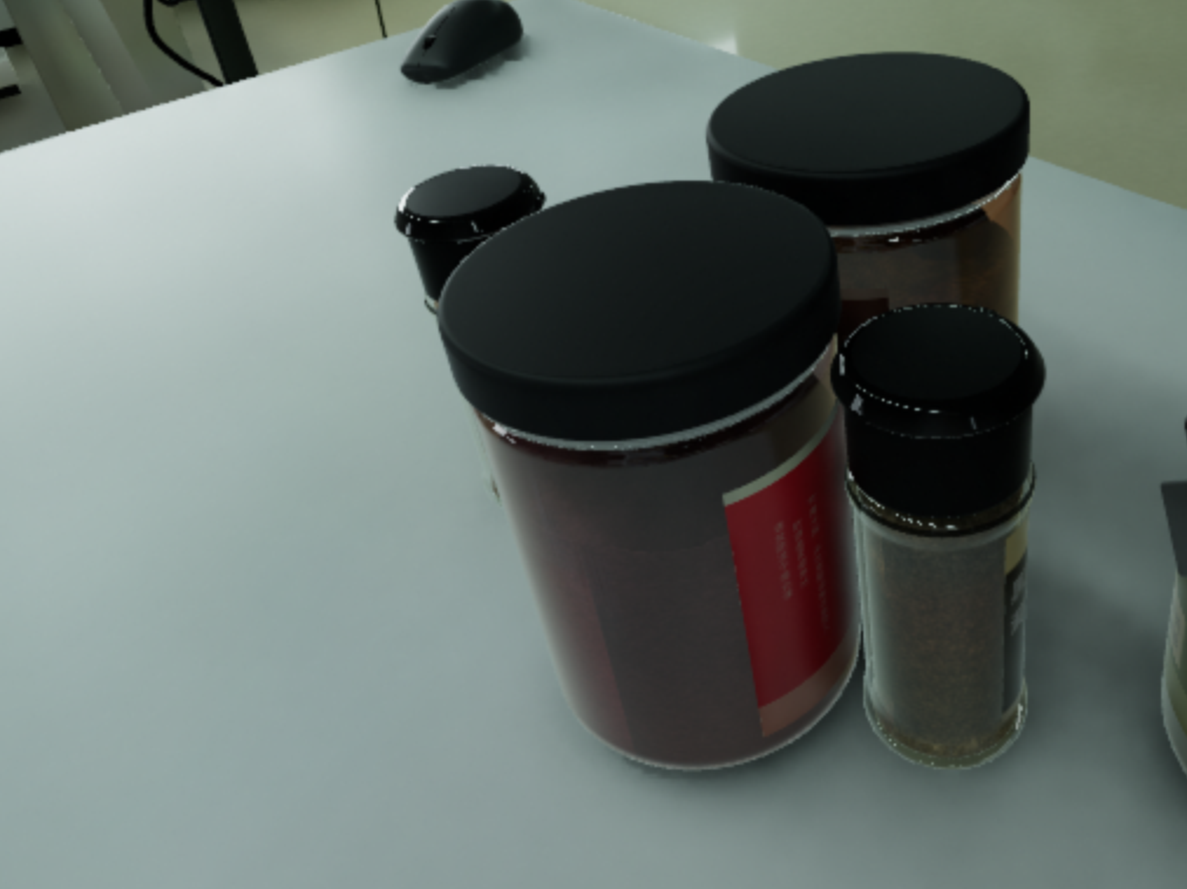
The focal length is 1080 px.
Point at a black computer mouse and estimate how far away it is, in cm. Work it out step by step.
Pixel: (460, 38)
Opposite edges: (401, 68), (513, 7)
Apparent size = sqrt((513 - 401)**2 + (68 - 7)**2) = 128 px
Physical size ~ 9.2 cm
Depth = focal length * physical size / apparent size = 1080 * 9.2 / 128 = 77.6 cm
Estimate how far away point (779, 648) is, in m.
0.24
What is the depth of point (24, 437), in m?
0.43
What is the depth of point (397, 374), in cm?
43.6
